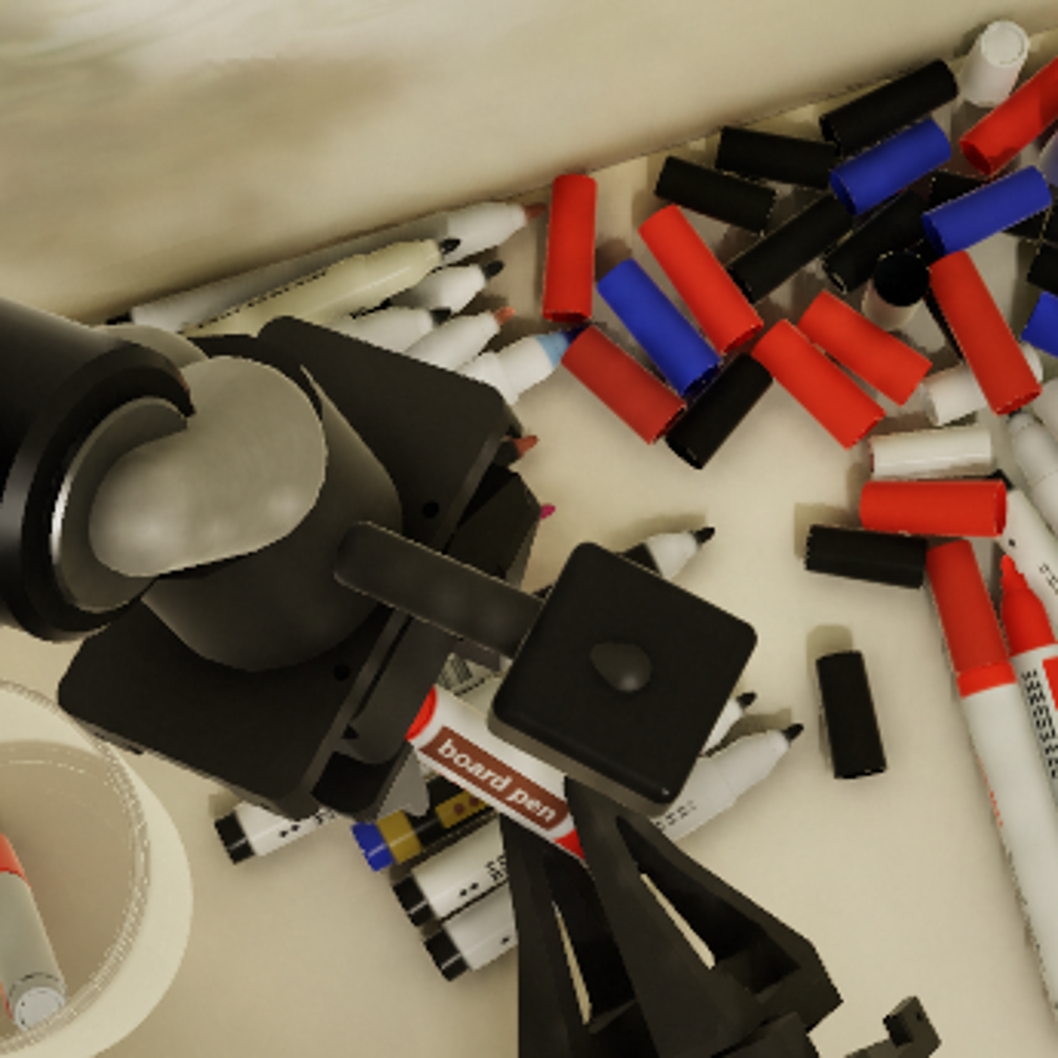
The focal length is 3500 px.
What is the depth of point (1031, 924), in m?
1.05
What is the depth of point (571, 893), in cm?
87.5
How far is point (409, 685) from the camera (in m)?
0.75
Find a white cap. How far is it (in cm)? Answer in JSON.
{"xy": [943, 458], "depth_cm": 107.5}
